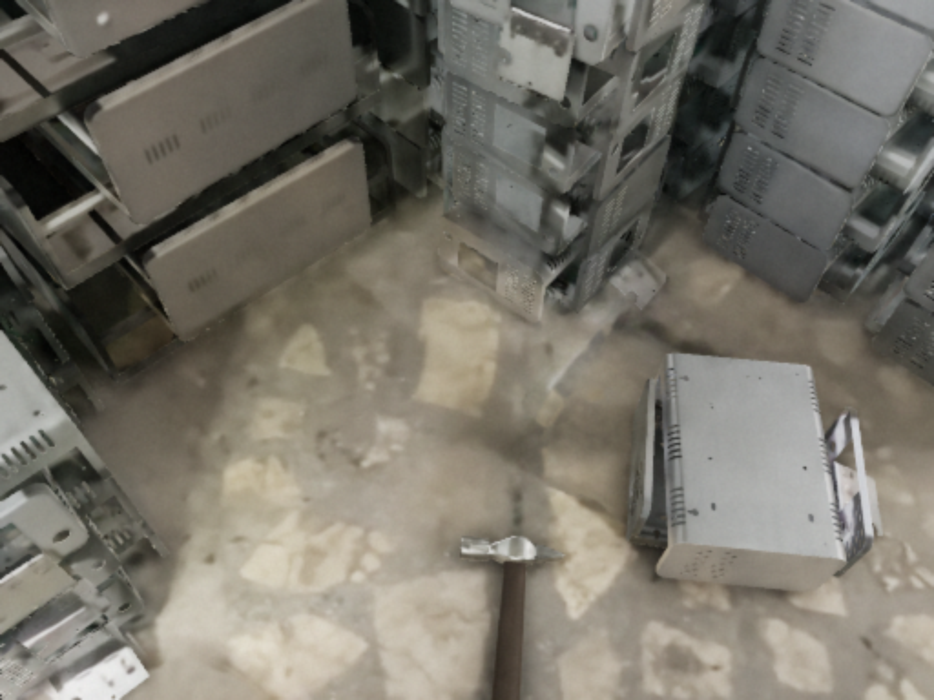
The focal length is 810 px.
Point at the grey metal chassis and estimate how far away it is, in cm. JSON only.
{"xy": [774, 545], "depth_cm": 87.4}
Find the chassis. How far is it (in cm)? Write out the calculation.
Position in the image: (821, 128)
Endpoints: (740, 99), (882, 146)
Apparent size = √((882 − 740)² + (146 − 99)²) = 150 px
Physical size ≈ 19.1 cm
Distance from the camera = focal length × physical size / apparent size = 810 × 19.1 / 150 = 103.1 cm
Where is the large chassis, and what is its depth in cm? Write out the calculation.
Position in the image: (183, 143)
Endpoints: (86, 176), (351, 47)
Apparent size = √((351 − 86)² + (176 − 47)²) = 295 px
Physical size ≈ 33.4 cm
Distance from the camera = focal length × physical size / apparent size = 810 × 33.4 / 295 = 91.7 cm
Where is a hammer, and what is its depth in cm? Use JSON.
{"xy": [509, 658], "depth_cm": 88.8}
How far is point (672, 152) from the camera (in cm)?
125.2
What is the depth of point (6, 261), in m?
0.848
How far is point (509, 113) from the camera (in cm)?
111.8
